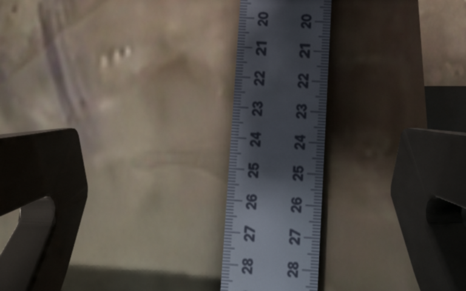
<question>To grab point 178,280, do I steer left or right?</question>
<answer>Measured against the claw, point 178,280 lies left.</answer>
<question>Give the straight-line distance between point 249,118 and the tool tip.</question>
<answer>Distance from the fingertips to point 249,118: 5.8 centimetres.</answer>
<question>From the wrist camera view, how far is point 185,54 from the fingertips?</question>
<answer>From the fingertips, the distance to point 185,54 comes to 7.6 centimetres.</answer>
